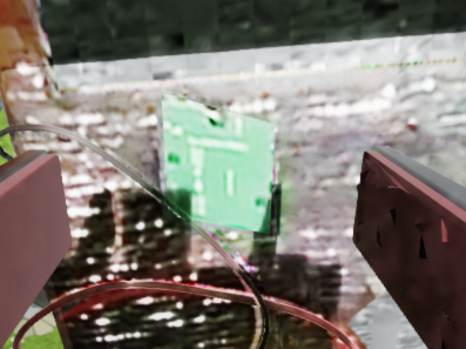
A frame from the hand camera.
Query: I'm about to grab the green circuit board at (217,152). How wide is it?
Result: 0.041 m
